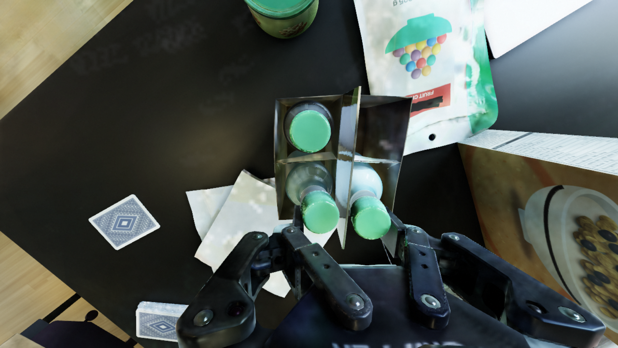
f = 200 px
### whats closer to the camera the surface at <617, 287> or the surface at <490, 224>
surface at <617, 287>

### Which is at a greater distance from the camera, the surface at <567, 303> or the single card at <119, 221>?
single card at <119, 221>

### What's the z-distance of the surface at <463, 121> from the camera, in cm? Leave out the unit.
27.0

